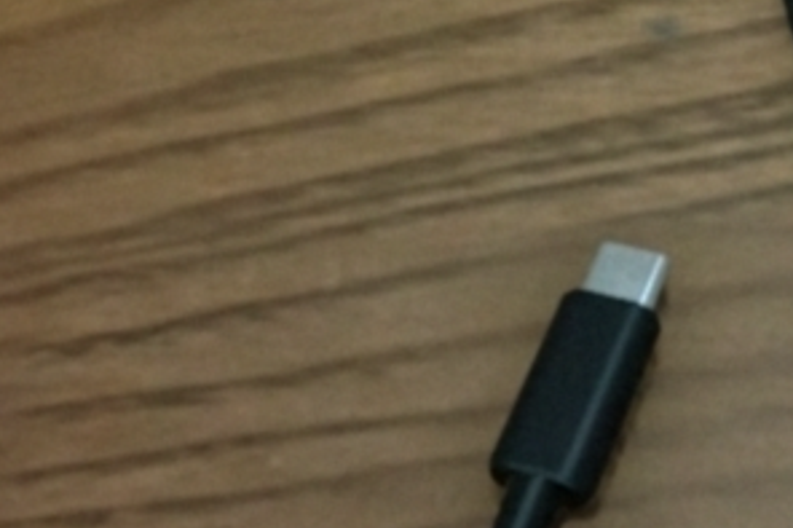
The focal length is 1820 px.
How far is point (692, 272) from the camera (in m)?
0.204
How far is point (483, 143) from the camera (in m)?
0.219
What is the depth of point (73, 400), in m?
0.203
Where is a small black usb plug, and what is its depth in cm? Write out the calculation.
Location: (604, 333)
Edges: (519, 387), (621, 430)
Span in pixels = sqrt((621 - 519)**2 + (430 - 387)**2) = 111 px
Real span ~ 1.2 cm
Depth = focal length * real span / span in pixels = 1820 * 1.2 / 111 = 19.7 cm
